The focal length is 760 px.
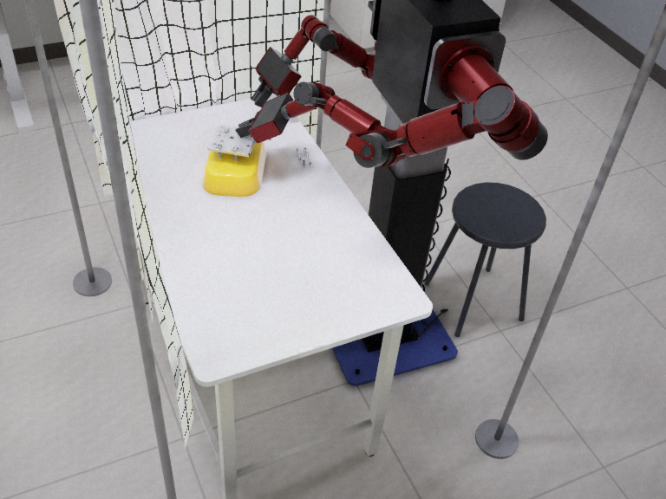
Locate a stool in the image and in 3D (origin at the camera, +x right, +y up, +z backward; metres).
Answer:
[480, 207], at (0.503, 0.143, -2.596)

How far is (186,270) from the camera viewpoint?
75.51 inches

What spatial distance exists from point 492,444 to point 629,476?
43.8 cm

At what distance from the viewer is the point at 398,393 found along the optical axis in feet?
8.490

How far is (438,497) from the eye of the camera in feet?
7.630

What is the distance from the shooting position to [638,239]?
3230 mm

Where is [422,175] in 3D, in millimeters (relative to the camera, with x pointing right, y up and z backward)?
(257, 213, -2190)

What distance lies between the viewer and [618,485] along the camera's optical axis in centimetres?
239.5

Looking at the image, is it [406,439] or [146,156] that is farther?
[406,439]

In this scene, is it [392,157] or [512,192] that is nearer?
[392,157]

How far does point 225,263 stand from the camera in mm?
1944

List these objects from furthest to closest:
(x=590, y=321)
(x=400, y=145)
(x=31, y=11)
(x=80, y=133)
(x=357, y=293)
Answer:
(x=80, y=133) > (x=590, y=321) > (x=31, y=11) > (x=357, y=293) > (x=400, y=145)

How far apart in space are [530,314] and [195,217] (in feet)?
4.681

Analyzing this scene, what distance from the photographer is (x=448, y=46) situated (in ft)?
5.814

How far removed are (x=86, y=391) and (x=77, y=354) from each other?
0.523 ft

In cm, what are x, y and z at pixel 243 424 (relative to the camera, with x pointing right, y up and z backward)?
(-28.9, -56.6, -246.2)

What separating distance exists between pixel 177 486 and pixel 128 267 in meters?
1.229

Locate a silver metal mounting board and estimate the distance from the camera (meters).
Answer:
(231,144), 2.121 meters

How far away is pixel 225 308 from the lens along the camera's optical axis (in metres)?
1.837
